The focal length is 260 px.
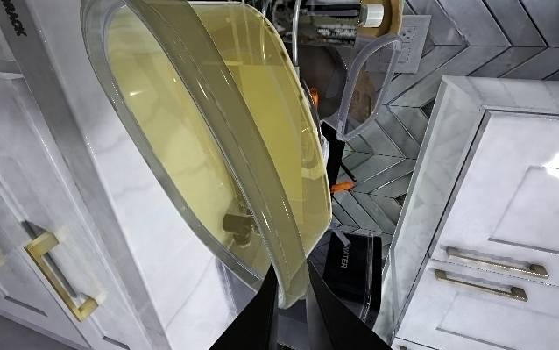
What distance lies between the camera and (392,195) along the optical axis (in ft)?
2.73

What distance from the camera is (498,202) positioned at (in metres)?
0.42

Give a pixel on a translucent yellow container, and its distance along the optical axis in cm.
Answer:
(216,153), 22.7 cm

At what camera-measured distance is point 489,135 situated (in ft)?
1.25

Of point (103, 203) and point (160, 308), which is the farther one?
point (160, 308)

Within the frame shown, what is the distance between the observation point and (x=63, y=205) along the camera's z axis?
0.26 meters

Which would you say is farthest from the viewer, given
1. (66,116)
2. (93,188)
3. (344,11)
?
(344,11)

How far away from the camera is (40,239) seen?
0.30 m

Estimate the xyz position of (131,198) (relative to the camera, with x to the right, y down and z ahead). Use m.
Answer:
(-0.139, 0.022, 0.241)

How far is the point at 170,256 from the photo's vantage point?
0.31m

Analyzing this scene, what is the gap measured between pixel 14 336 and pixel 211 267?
602mm

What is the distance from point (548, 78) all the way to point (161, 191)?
2.712 feet

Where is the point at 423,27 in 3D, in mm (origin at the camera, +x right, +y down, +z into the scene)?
(336, -342, 596)

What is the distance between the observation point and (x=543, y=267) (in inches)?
17.72

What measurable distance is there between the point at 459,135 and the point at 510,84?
0.17 meters

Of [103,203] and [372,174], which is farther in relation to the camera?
[372,174]

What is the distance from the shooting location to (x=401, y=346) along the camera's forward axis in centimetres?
68.6

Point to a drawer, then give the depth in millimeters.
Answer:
[16,280], 458 millimeters

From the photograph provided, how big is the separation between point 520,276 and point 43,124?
73.5cm

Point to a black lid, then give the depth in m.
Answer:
[377, 263], 0.387 m
